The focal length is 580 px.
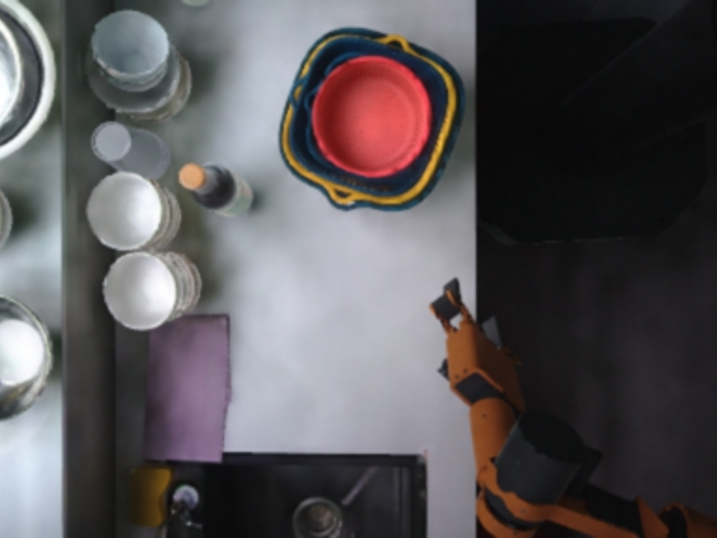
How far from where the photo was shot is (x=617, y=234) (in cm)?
126.4

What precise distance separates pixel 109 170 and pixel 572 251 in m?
1.25

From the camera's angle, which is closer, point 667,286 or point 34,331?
point 34,331

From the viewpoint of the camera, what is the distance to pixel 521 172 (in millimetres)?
1264

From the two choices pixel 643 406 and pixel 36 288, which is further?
pixel 643 406

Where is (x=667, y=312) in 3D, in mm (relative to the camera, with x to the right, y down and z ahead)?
(866, 123, 1660)

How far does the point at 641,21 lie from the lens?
1260 mm

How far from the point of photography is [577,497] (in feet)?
1.50

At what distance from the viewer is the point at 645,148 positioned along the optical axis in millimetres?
1263

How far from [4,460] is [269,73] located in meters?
0.71

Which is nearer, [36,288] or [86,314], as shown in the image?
[36,288]

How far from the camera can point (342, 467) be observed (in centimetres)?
119.0

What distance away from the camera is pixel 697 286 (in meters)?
1.66

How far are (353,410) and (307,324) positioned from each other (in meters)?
0.16

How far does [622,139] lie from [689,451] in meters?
1.09

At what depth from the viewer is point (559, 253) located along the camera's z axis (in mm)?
1661

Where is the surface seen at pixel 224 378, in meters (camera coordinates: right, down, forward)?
(-0.224, 0.183, 0.962)
